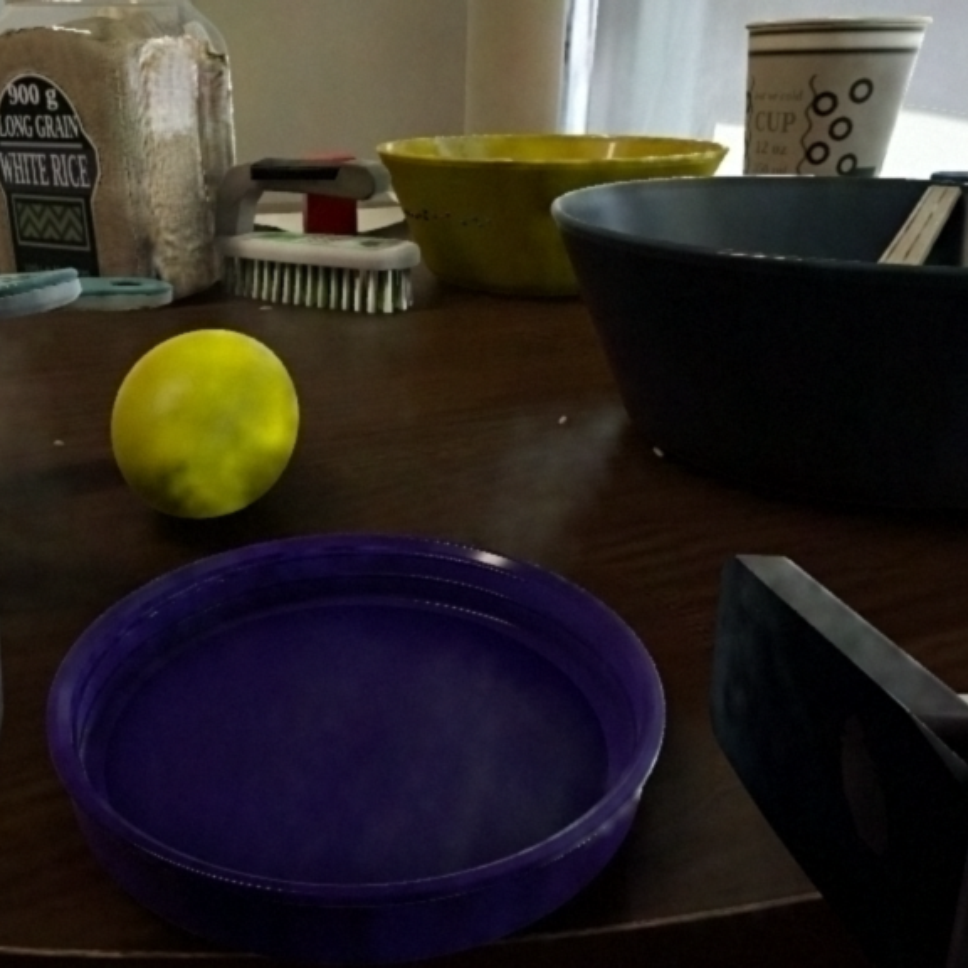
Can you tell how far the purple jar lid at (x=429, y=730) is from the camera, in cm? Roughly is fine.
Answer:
Estimated at 16 cm.
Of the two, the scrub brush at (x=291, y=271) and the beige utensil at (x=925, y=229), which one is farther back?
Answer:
Farther: the scrub brush
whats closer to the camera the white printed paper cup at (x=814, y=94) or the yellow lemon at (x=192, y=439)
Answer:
The yellow lemon, by the look of it.
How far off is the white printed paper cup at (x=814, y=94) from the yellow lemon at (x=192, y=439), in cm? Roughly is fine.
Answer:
Just about 43 cm.
